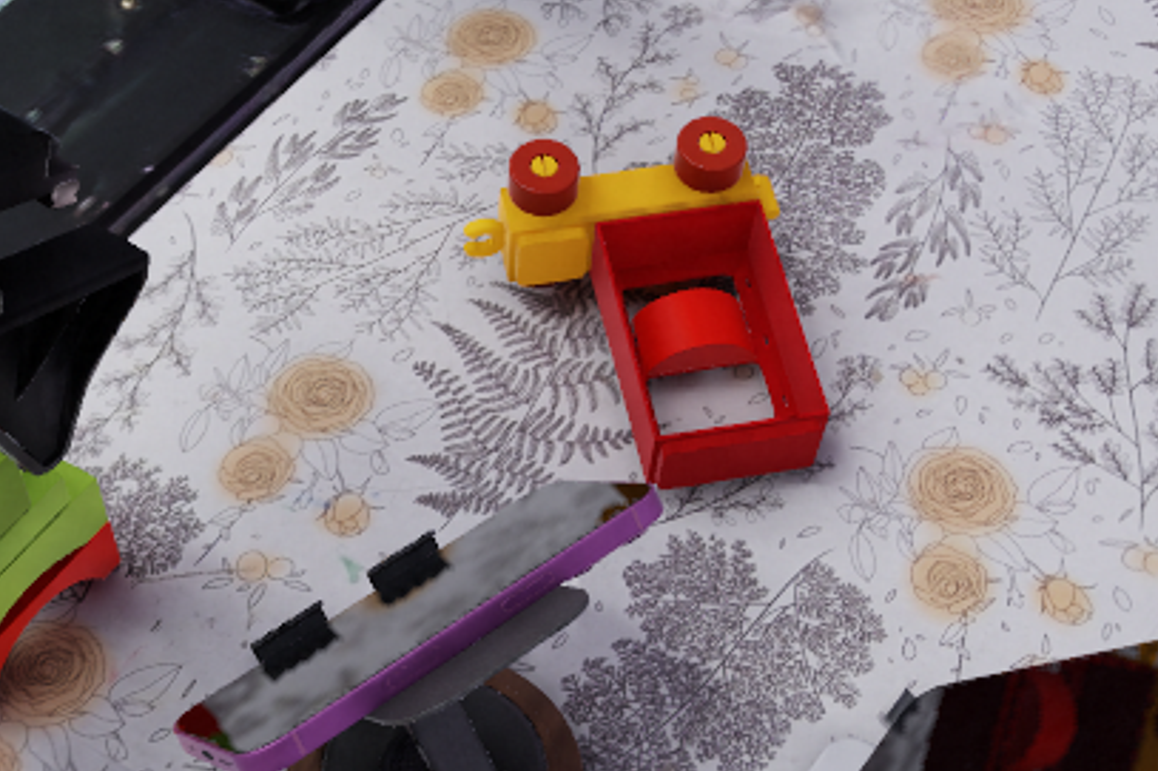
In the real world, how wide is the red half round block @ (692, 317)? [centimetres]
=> approximately 3 cm
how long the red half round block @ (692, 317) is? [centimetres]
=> approximately 4 cm
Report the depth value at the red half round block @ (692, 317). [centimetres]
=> approximately 70 cm
